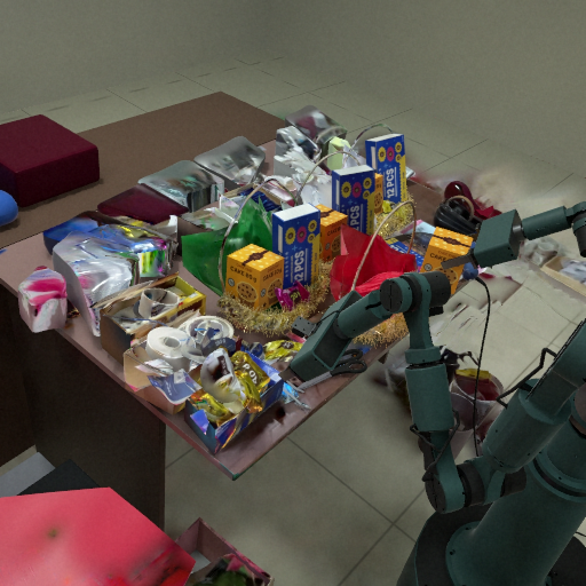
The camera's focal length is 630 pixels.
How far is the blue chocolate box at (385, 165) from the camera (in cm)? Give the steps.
Physical size ≈ 17.6 cm
Edge pixels: (384, 135), (387, 201)
Size in pixels = √((387 - 384)² + (201 - 135)²) = 66 px
Distance from the camera = focal length × physical size / size in pixels = 630 × 17.6 / 66 = 168.0 cm
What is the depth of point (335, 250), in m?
1.488
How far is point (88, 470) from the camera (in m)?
1.635
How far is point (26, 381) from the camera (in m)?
1.643
